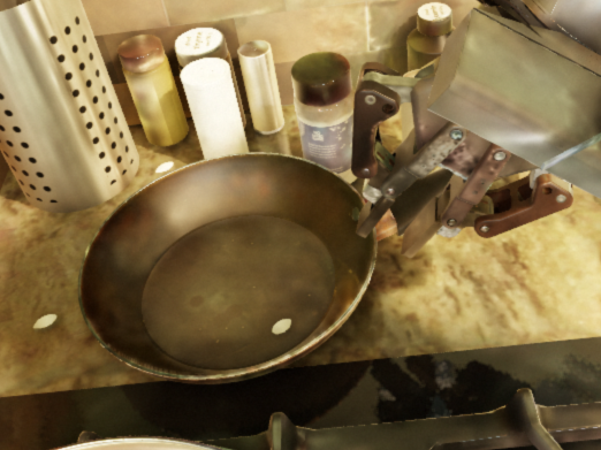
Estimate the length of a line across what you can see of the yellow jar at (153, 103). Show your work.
Physical size ≈ 3.8 cm
Edges: (137, 109), (179, 96)
Size in the image = √((179 − 137)² + (109 − 96)²) = 44 px
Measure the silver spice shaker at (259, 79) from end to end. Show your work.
Physical size ≈ 8.3 cm
Edges: (252, 40), (270, 133)
Size in the image = √((270 − 252)² + (133 − 40)²) = 95 px
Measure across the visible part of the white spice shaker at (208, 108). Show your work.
Physical size ≈ 3.7 cm
Edges: (191, 113), (237, 102)
Size in the image = √((237 − 191)² + (113 − 102)²) = 47 px
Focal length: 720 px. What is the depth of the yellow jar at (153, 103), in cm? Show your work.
Depth = focal length × physical size ÷ size in the image = 720 × 3.8 ÷ 44 = 62.2 cm
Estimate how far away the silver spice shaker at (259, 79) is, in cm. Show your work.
Depth = focal length × physical size ÷ size in the image = 720 × 8.3 ÷ 95 = 62.9 cm
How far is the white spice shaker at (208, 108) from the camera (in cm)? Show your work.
Depth = focal length × physical size ÷ size in the image = 720 × 3.7 ÷ 47 = 56.7 cm
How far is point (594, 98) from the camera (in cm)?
26.6
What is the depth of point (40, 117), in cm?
52.5
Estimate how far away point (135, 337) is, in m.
0.475
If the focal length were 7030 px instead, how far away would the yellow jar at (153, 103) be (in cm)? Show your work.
Depth = focal length × physical size ÷ size in the image = 7030 × 3.8 ÷ 44 = 607.1 cm
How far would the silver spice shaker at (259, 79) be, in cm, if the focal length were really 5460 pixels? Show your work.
Depth = focal length × physical size ÷ size in the image = 5460 × 8.3 ÷ 95 = 477.0 cm
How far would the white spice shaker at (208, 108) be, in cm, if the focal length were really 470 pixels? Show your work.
Depth = focal length × physical size ÷ size in the image = 470 × 3.7 ÷ 47 = 37.0 cm
